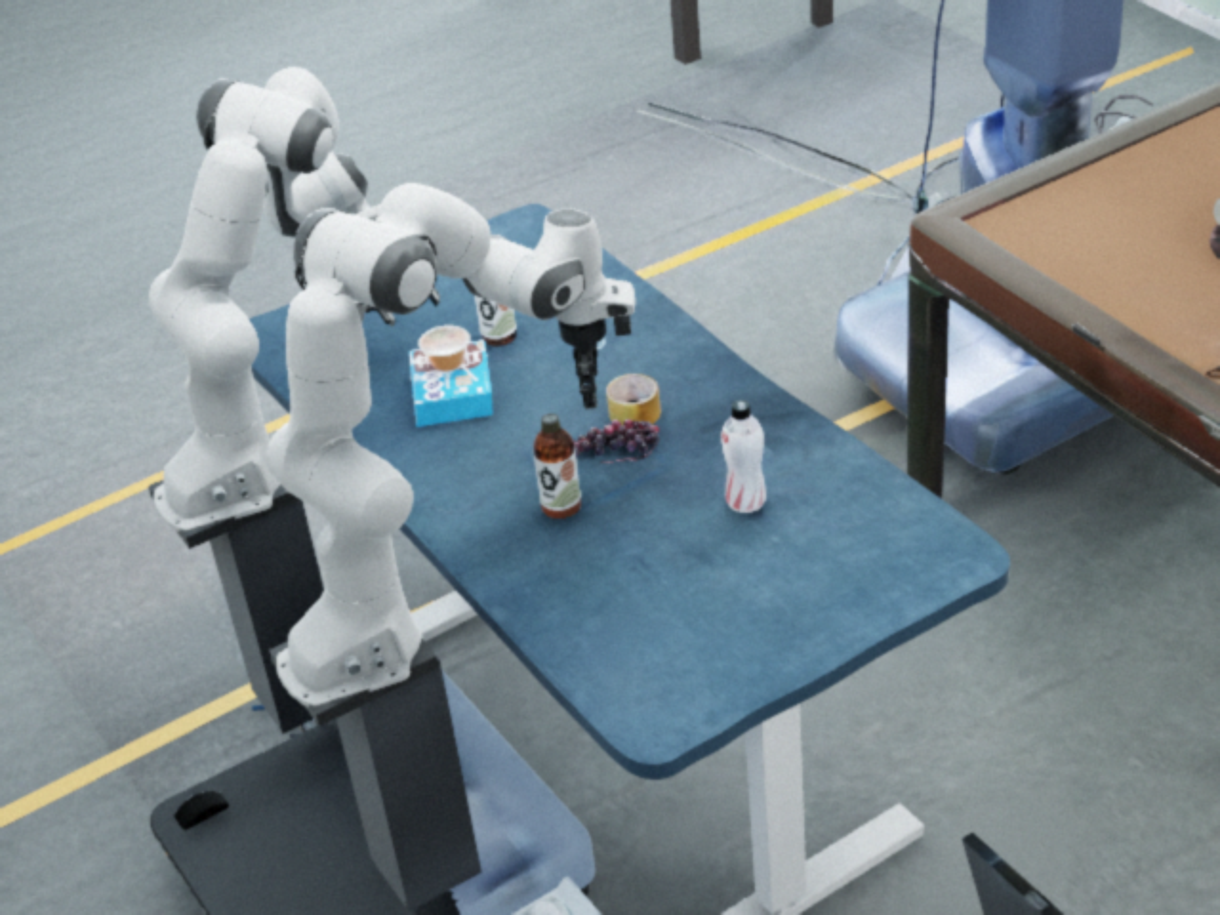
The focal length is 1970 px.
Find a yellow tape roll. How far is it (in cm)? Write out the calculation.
Pixel: (618, 403)
Endpoints: (608, 400), (659, 397)
Apparent size = √((659 − 608)² + (400 − 397)²) = 51 px
Real size ≈ 8.8 cm
Distance = focal length × real size ÷ apparent size = 1970 × 8.8 ÷ 51 = 339.9 cm
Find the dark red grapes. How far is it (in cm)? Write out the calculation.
Pixel: (603, 435)
Endpoints: (577, 437), (659, 440)
Apparent size = √((659 − 577)² + (440 − 437)²) = 82 px
Real size ≈ 14.0 cm
Distance = focal length × real size ÷ apparent size = 1970 × 14.0 ÷ 82 = 336.3 cm
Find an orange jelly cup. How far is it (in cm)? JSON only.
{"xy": [439, 340], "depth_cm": 349.3}
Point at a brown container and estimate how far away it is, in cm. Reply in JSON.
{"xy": [559, 464], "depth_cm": 317.3}
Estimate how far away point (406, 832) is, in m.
3.181
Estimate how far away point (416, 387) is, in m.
3.481
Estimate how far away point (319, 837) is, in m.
3.634
